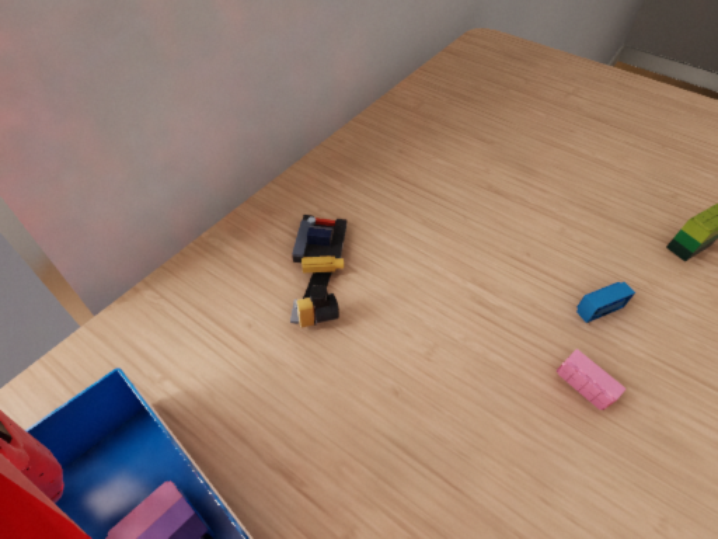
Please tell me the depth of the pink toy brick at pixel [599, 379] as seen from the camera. 24.7cm
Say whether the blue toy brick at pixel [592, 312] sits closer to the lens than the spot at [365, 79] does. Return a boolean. true
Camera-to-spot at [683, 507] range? 22.3cm
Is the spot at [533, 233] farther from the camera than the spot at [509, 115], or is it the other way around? the spot at [509, 115]
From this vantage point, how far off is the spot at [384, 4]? 38.0cm
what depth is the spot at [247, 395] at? 25.2cm
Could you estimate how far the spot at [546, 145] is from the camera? 40.4cm
